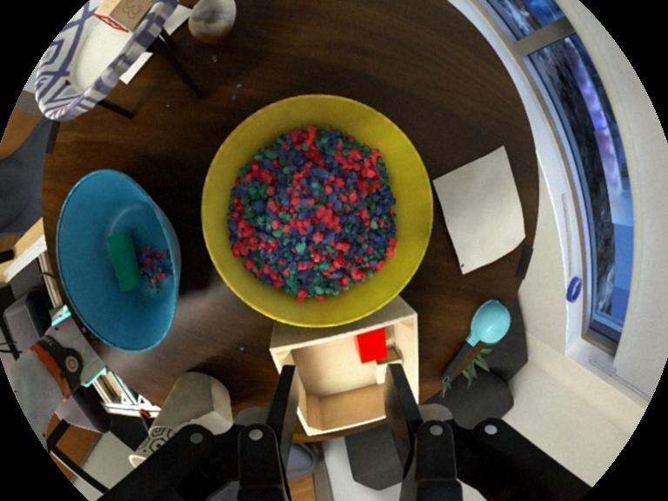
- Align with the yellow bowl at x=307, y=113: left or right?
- left
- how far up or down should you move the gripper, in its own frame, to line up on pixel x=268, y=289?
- up: 0.5 inches
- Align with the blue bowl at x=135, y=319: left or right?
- left
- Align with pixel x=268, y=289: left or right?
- left
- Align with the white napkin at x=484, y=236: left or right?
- right
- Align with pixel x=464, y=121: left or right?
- right
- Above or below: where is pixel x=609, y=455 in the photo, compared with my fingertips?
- below
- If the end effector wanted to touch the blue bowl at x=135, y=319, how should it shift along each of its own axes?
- left: 8.8 inches, down: 1.2 inches, forward: 3.5 inches
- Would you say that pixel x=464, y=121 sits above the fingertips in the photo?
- yes
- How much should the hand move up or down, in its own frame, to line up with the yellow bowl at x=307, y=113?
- up: 6.0 inches
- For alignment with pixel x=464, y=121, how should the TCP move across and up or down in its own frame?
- right: 6.0 inches, up: 7.5 inches
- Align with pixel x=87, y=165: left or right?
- left
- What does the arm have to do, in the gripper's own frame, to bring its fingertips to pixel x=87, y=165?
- left: 12.5 inches, up: 6.0 inches, forward: 4.0 inches
